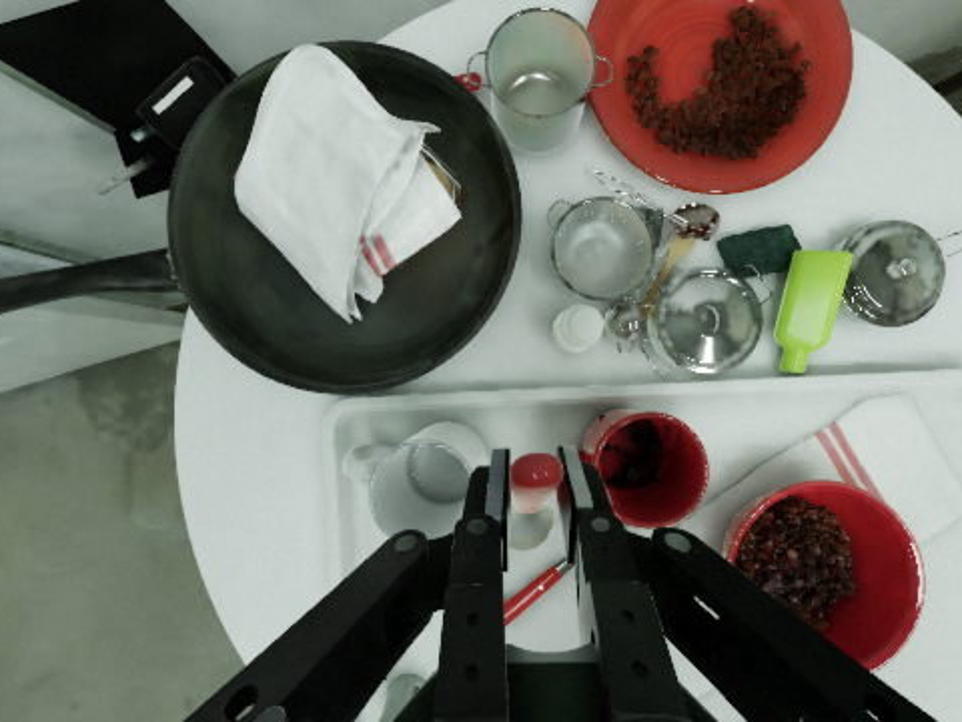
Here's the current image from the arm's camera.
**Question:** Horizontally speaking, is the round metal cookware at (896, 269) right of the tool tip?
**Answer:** Yep.

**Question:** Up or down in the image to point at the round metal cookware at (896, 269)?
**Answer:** Up.

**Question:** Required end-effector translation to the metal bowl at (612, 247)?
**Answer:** Right 0.090m; up 0.063m; forward 0.271m.

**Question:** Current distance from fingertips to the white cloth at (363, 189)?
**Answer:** 0.250m.

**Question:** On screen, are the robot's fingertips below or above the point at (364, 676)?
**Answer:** Above.

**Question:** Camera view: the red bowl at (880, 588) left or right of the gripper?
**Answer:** Right.

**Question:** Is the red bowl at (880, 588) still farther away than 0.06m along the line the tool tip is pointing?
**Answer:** Yep.

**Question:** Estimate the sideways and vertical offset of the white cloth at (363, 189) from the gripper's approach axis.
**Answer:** Left 0.121m; up 0.110m.

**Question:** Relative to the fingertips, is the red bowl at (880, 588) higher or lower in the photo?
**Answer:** Lower.

